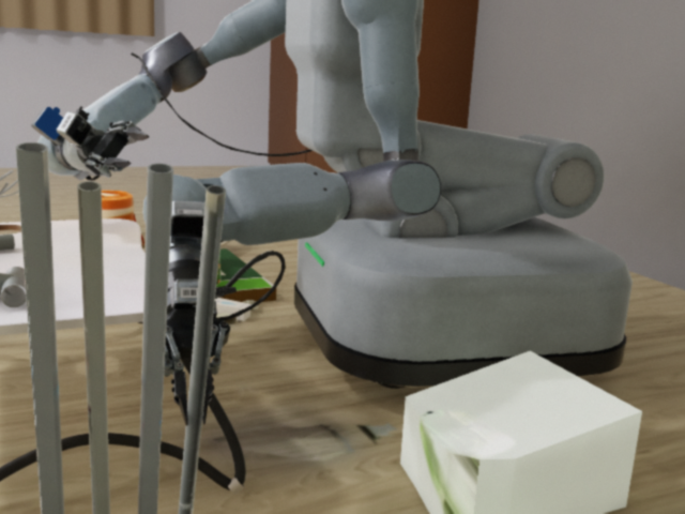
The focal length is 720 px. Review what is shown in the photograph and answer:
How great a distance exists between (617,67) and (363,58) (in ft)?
4.845

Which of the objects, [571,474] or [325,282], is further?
[325,282]

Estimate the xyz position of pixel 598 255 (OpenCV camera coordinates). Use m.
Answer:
(0.479, -0.003, 1.350)

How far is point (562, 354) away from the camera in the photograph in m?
1.302

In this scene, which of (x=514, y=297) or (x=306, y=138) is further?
(x=306, y=138)

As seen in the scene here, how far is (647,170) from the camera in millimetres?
2213

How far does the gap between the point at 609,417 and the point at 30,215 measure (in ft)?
2.514

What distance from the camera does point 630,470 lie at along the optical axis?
39.46 inches

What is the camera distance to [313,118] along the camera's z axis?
1296 mm

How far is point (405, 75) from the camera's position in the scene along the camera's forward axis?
1.097m

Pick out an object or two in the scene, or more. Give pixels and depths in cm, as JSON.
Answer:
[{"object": "white box", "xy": [490, 437], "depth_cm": 94.9}]

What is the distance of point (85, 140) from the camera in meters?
1.240

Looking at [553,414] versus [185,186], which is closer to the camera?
[185,186]

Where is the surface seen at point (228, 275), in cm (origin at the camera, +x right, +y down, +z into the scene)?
(-29.7, 4.9, 188.1)

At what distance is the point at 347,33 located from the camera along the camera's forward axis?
1196 millimetres

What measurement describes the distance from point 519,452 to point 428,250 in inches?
18.49

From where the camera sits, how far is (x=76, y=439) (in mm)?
950

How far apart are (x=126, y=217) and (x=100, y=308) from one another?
48.32 inches
